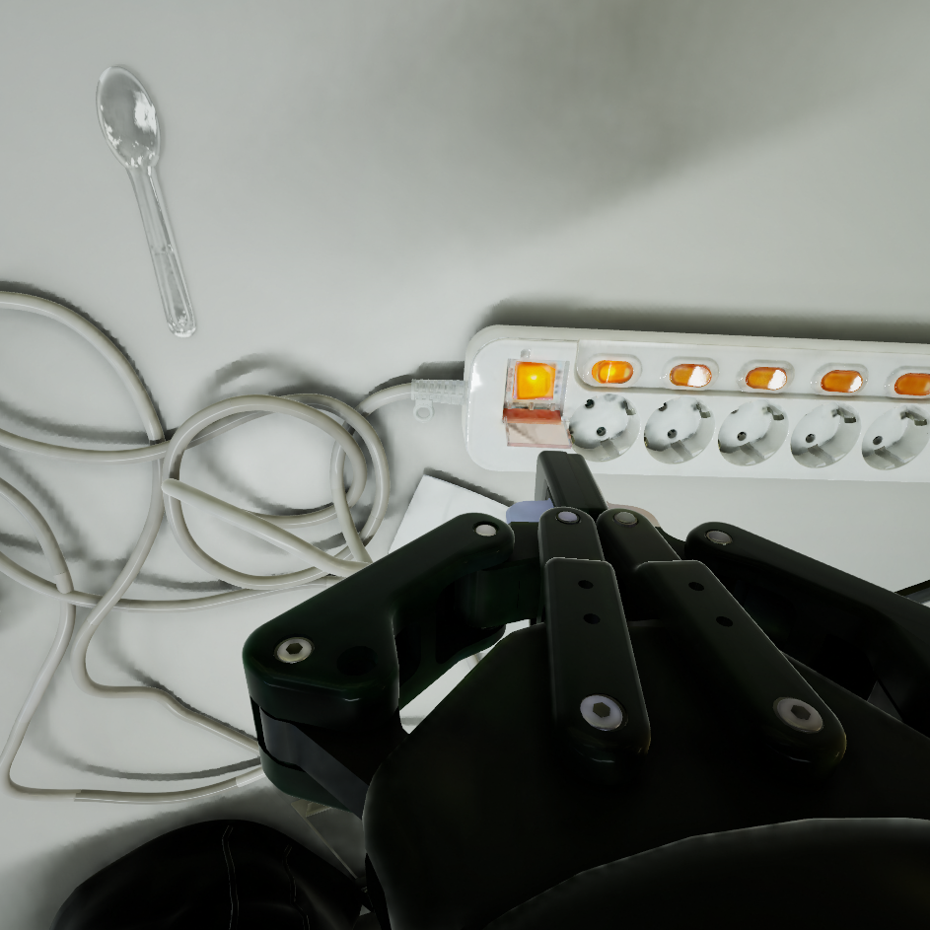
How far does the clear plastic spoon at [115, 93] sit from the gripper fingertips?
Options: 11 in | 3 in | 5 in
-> 11 in
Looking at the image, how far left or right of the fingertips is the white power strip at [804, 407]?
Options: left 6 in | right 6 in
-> right 6 in
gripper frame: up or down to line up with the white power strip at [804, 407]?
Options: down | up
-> down
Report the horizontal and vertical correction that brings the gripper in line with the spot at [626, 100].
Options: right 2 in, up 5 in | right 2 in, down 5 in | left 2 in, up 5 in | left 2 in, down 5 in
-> right 2 in, up 5 in
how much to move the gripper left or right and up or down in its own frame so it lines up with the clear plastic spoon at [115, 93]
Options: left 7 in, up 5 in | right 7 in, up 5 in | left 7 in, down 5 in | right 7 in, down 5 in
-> left 7 in, up 5 in
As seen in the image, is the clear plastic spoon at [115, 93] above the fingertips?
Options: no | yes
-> yes
